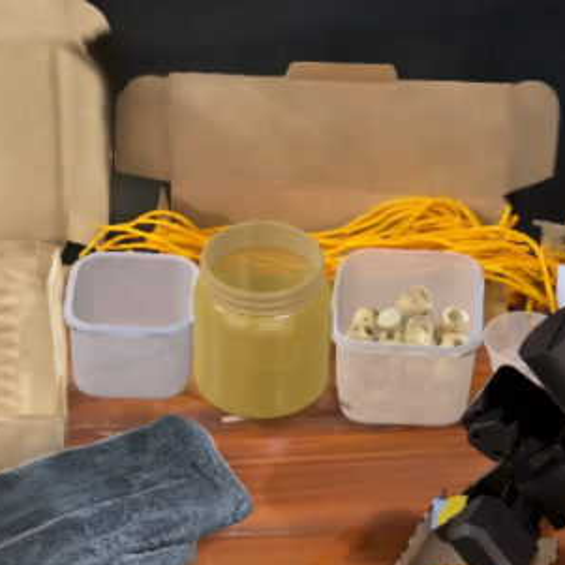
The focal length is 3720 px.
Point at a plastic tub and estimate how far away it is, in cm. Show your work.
Pixel: (106, 305)
Endpoints: (124, 397), (134, 251)
Apparent span = sqrt((134 - 124)**2 + (397 - 251)**2) = 146 px
Actual span ~ 11.5 cm
Depth = focal length * actual span / apparent span = 3720 * 11.5 / 146 = 293.0 cm
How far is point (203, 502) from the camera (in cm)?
270.4
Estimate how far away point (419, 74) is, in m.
2.97
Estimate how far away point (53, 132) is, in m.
2.87
